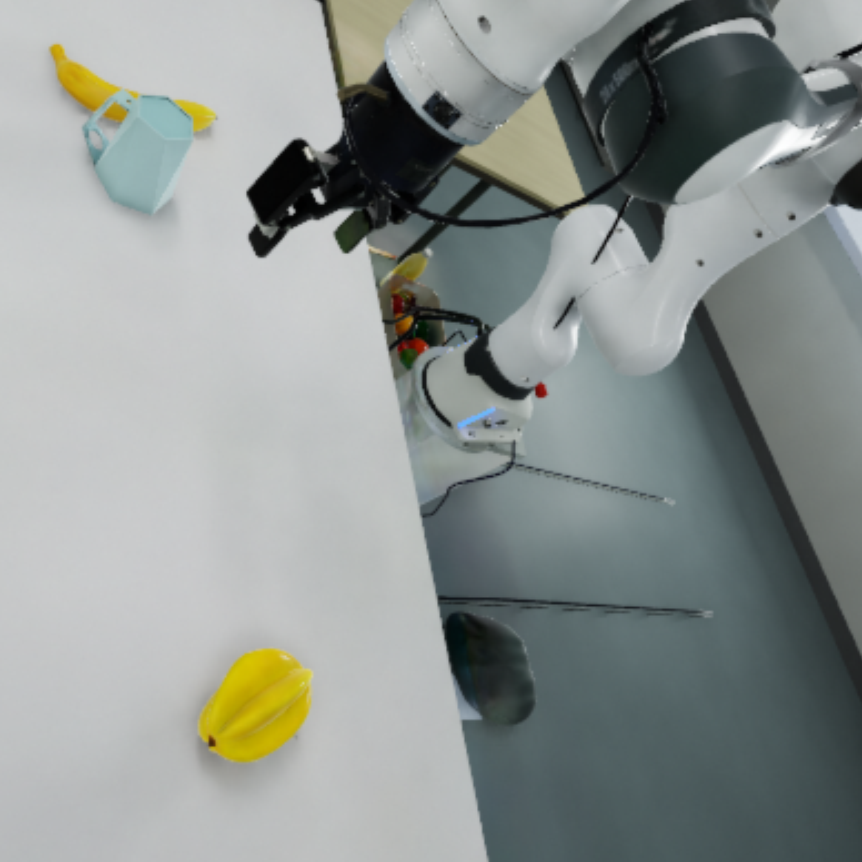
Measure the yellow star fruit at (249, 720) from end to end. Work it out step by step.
Physical size ≈ 9.7 cm
Edge pixels: (226, 757), (292, 655)
Size in the image = sqrt((292 - 226)^2 + (757 - 655)^2) = 121 px
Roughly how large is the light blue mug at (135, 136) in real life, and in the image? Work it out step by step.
Physical size ≈ 12.0 cm
Edge pixels: (112, 201), (151, 95)
Size in the image = sqrt((151 - 112)^2 + (201 - 95)^2) = 113 px
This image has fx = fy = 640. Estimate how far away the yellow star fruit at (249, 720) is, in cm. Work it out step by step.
Depth = focal length * physical size / size in the image = 640 * 9.7 / 121 = 51.3 cm
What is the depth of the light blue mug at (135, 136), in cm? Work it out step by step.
Depth = focal length * physical size / size in the image = 640 * 12.0 / 113 = 68.0 cm
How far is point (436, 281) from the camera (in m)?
2.394
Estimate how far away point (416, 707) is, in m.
0.663
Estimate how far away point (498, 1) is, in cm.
33.7
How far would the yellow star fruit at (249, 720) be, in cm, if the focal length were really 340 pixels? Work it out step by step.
Depth = focal length * physical size / size in the image = 340 * 9.7 / 121 = 27.3 cm
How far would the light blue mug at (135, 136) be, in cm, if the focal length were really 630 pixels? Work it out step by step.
Depth = focal length * physical size / size in the image = 630 * 12.0 / 113 = 66.9 cm
